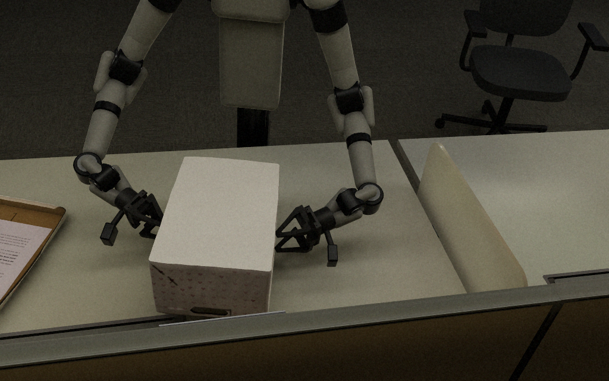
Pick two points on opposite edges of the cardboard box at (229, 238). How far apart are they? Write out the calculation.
True size ≈ 24.8 cm
Opposite edges: (157, 233), (275, 242)
Size in the image = sqrt((275 - 157)^2 + (242 - 233)^2) = 118 px
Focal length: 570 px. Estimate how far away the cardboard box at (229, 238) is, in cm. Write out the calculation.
Distance from the camera = focal length * true size / size in the image = 570 * 24.8 / 118 = 119.8 cm
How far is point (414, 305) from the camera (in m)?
1.028
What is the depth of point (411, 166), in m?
1.774
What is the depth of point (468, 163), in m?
1.807
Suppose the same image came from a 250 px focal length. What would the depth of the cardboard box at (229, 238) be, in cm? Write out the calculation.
Distance from the camera = focal length * true size / size in the image = 250 * 24.8 / 118 = 52.5 cm
